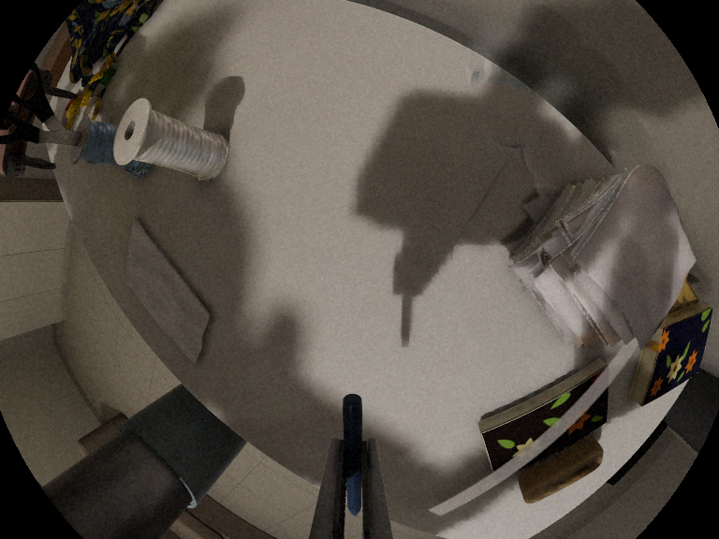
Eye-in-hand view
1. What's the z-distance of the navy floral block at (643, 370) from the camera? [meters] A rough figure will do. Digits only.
0.16
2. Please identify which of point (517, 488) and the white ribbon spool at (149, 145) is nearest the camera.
white ribbon spool at (149, 145)
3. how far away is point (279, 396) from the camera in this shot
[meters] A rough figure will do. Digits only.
0.25
